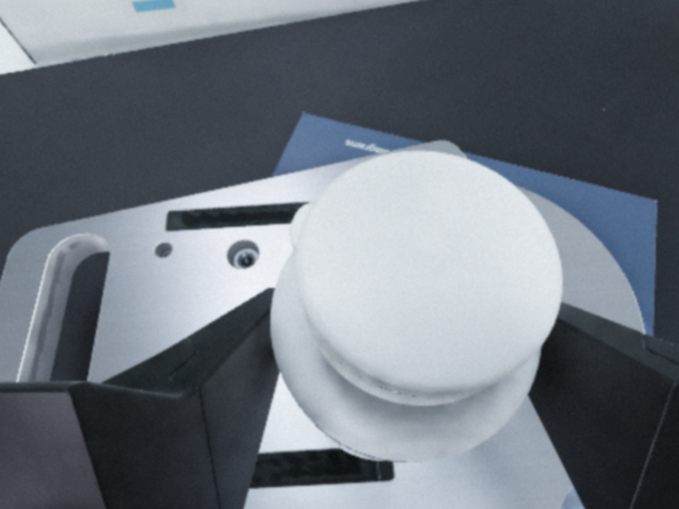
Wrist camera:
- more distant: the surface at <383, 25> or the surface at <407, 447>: The surface at <383, 25>
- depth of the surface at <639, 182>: 28.9 cm
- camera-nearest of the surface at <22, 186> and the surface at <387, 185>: The surface at <387, 185>
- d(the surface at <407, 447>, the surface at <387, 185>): 4.5 cm
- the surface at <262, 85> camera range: 33.4 cm
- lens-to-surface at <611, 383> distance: 6.9 cm
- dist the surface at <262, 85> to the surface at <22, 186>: 18.6 cm
